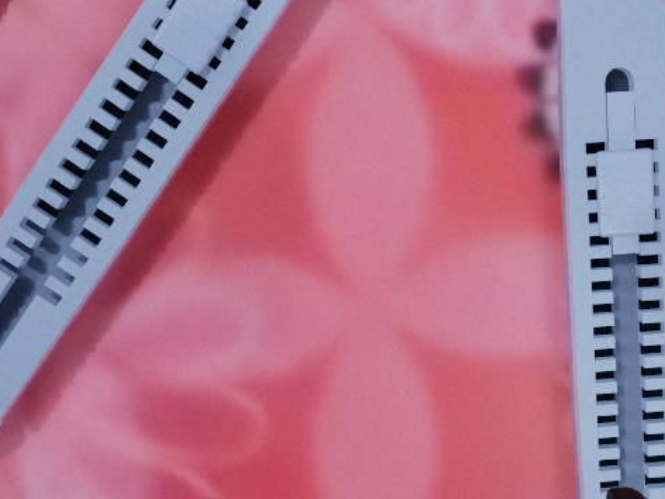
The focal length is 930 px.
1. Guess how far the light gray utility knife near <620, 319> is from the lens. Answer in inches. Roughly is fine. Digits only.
8
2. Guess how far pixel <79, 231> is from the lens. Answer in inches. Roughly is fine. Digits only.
8
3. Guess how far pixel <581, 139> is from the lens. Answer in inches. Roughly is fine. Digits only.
7
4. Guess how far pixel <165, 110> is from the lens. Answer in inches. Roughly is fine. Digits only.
8
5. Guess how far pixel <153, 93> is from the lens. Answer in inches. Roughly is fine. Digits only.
8
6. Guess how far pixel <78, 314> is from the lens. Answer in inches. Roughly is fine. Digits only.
8
